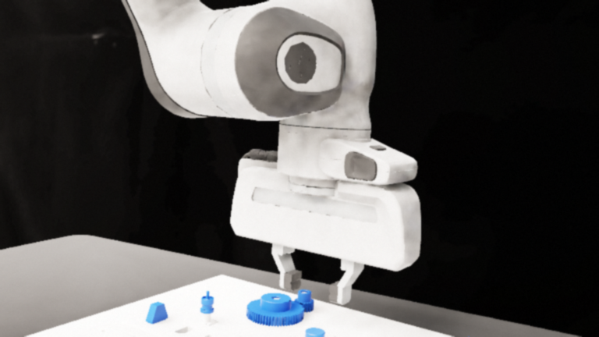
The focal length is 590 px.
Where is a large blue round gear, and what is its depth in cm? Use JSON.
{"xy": [265, 312], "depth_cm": 62.4}
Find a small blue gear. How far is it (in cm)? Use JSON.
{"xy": [306, 305], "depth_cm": 65.9}
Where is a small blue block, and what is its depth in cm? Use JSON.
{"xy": [154, 316], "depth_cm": 57.9}
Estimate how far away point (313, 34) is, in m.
0.47
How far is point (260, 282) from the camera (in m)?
0.78
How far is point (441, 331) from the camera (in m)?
0.65
